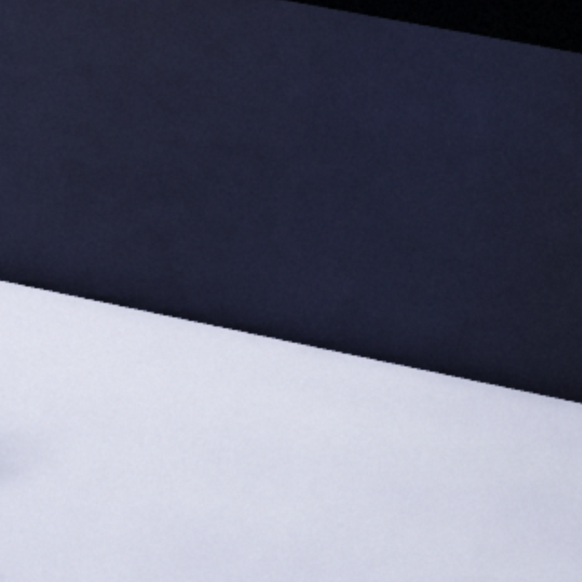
From the camera's point of view, is the spot at (367, 89) or the spot at (234, 383) farther away? Answer: the spot at (367, 89)
From the camera's point of view, is the spot at (48, 410) or the spot at (269, 109) farther away? Answer: the spot at (269, 109)
the depth at the spot at (292, 403)? Give it in inches. Answer: 7.1 inches
What distance is there between the spot at (234, 383) and the spot at (48, 410)? Give it in inches. Answer: 1.1 inches
Need depth of the spot at (454, 218) from the camera. Give it in inches. Answer: 8.2 inches
how about the spot at (497, 363), is it farther than 5 inches from the camera
Answer yes or no. Answer: yes
How far do you reckon the spot at (269, 109) is from the spot at (497, 363)? Give it in inches. Answer: 2.4 inches
